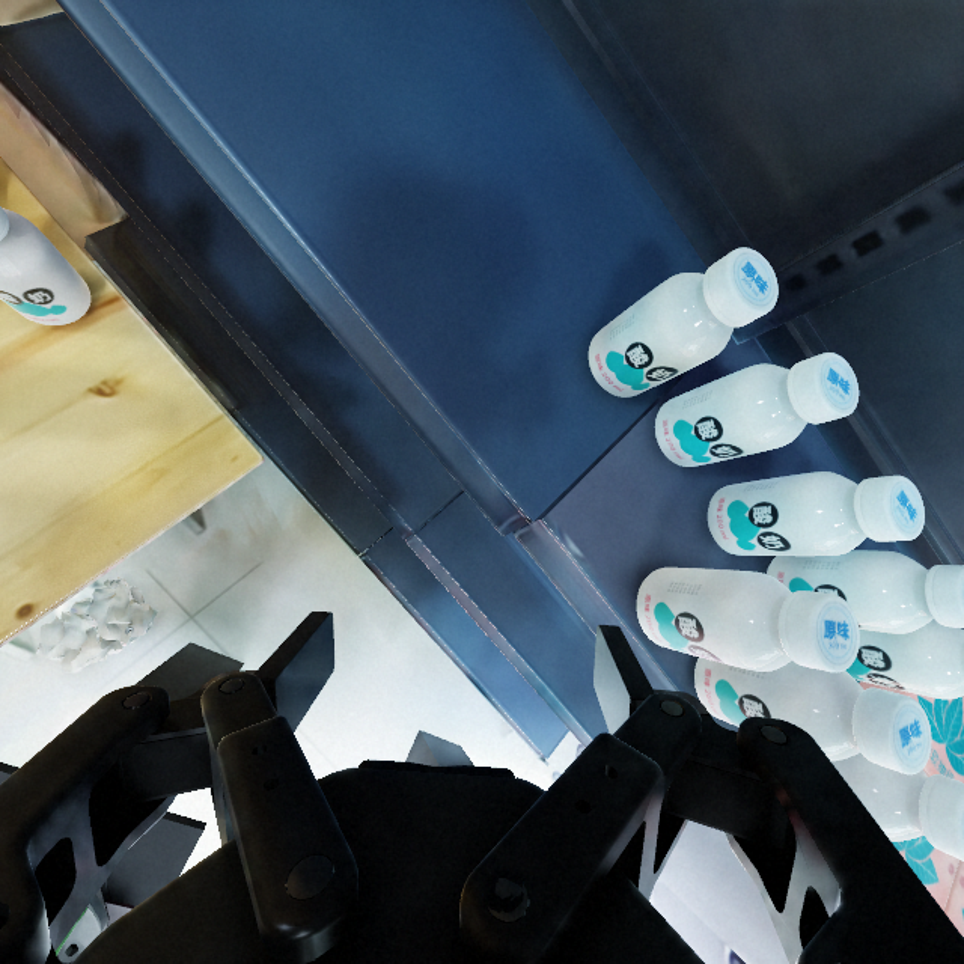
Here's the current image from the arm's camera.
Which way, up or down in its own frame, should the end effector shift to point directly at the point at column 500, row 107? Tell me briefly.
Move up.
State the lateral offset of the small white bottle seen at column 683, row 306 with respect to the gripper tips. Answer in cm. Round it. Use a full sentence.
To be in line with the small white bottle seen at column 683, row 306, the fingertips should slide 12 centimeters to the right.
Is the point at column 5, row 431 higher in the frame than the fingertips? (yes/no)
Yes.
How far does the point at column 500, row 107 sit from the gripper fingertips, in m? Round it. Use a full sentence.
The point at column 500, row 107 sits 0.41 meters from the gripper's fingertips.
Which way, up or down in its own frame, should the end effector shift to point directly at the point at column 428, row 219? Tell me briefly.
Go up.
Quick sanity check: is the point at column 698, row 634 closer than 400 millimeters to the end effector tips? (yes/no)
yes
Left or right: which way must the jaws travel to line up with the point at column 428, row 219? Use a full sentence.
In this image, the point at column 428, row 219 sits on the gripper's left.
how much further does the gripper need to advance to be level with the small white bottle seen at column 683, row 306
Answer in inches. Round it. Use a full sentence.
Measured along the approach axis, the fingertips are short of the small white bottle seen at column 683, row 306 by 5 inches.
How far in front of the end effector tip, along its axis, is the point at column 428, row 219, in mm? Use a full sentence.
The forward distance from the fingertips along the gripper's pointing direction to the point at column 428, row 219 is 201 millimeters.
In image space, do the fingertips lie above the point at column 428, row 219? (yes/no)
No.
